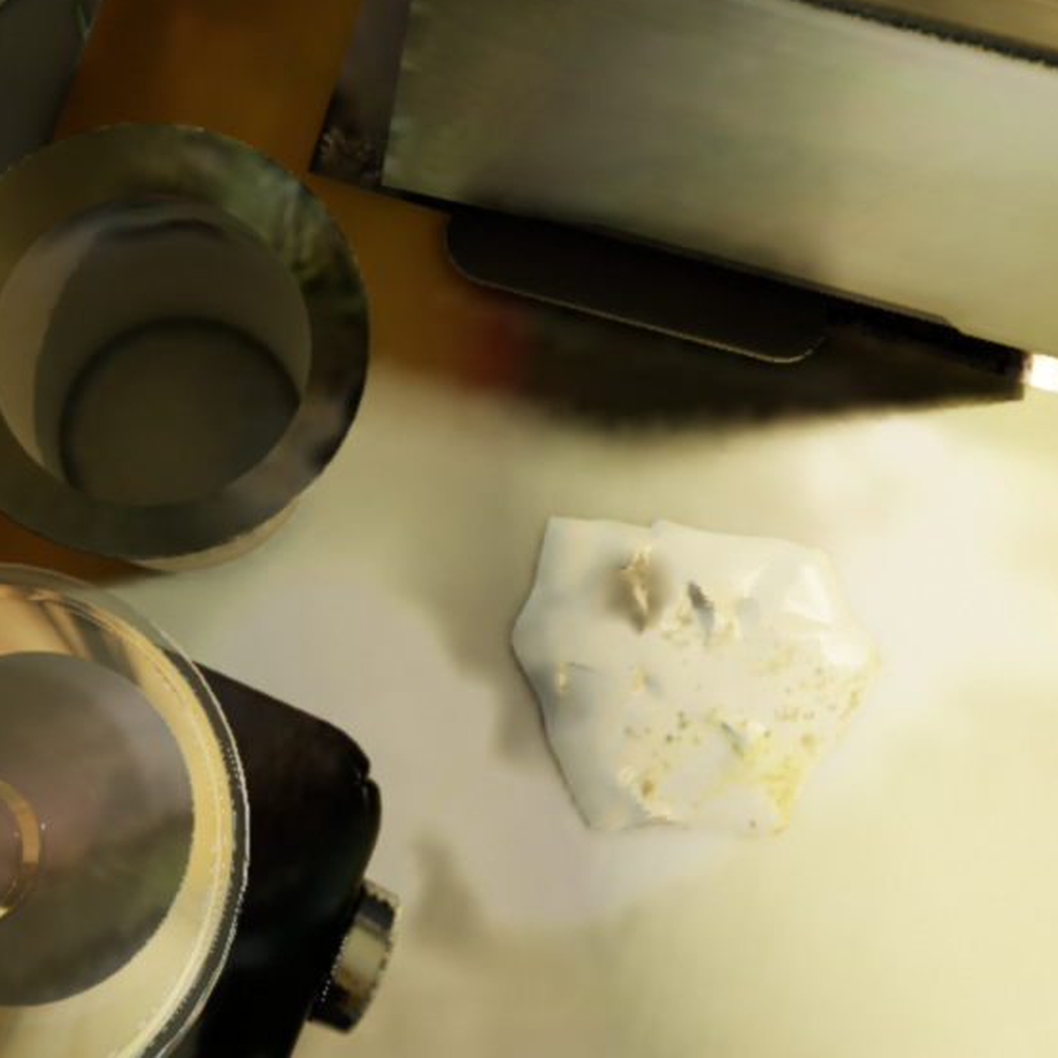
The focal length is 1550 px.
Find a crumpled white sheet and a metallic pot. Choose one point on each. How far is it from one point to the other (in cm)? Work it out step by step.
Crumpled white sheet: at (621, 667), depth ~ 60.6 cm
Metallic pot: at (110, 282), depth ~ 55.9 cm
Difference in the image plane ~ 24.2 cm
Depth difference = 60.6 - 55.9 = 4.7 cm
Distance = sqrt(difference in the image plane**2 + depth difference**2) = sqrt(24.2**2 + 4.7**2) = 24.7 cm
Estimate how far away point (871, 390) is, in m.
0.651
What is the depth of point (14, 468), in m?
0.449
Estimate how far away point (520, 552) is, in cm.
62.5
